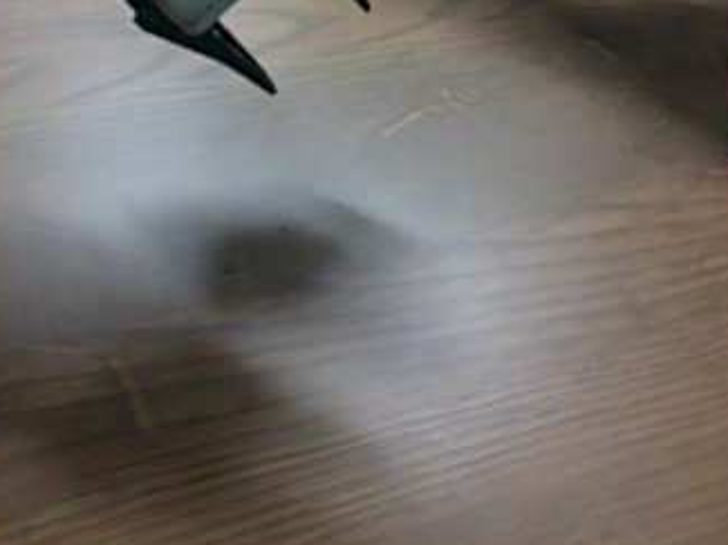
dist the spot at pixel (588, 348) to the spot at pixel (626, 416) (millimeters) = 36
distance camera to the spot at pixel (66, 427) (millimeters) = 320
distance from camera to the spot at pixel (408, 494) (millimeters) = 305
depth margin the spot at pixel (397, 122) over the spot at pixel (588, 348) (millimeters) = 91
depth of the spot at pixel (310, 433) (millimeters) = 320
